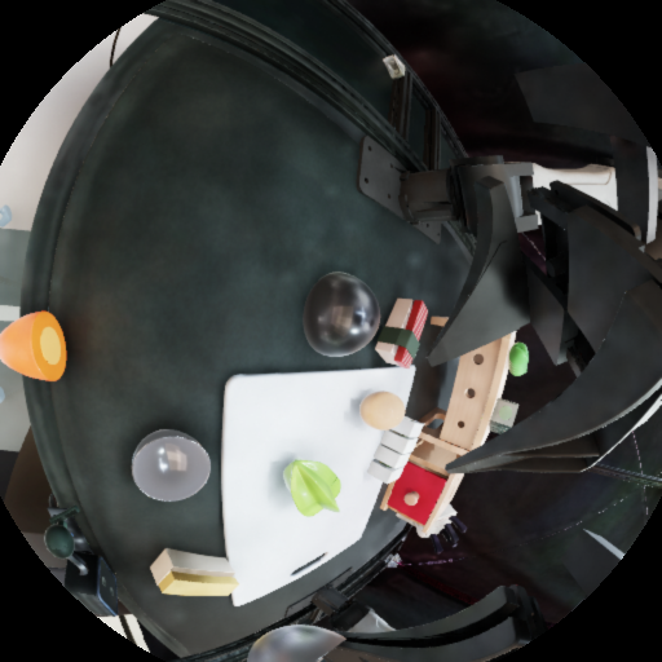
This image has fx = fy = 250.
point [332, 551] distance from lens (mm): 313
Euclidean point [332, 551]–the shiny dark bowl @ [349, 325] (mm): 393
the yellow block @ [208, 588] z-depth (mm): 124
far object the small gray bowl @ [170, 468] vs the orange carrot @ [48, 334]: small gray bowl
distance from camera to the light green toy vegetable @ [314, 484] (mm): 179
